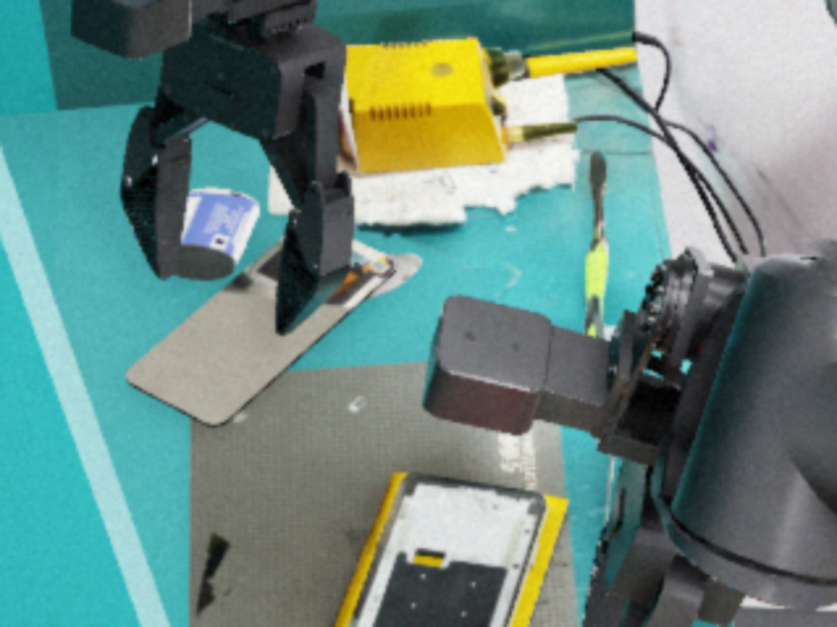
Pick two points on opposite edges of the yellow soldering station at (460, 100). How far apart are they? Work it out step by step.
Actual span ≈ 7.2 cm
Edge pixels: (456, 39), (465, 165)
Span in pixels = sqrt((465 - 456)^2 + (165 - 39)^2) = 126 px
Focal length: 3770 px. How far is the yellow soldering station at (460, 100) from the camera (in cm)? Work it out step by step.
Depth = focal length * actual span / span in pixels = 3770 * 7.2 / 126 = 215.4 cm
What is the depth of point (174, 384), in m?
2.019
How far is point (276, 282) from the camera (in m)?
2.074
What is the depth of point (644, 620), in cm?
159.4
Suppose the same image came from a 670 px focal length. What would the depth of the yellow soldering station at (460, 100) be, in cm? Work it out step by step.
Depth = focal length * actual span / span in pixels = 670 * 7.2 / 126 = 38.3 cm
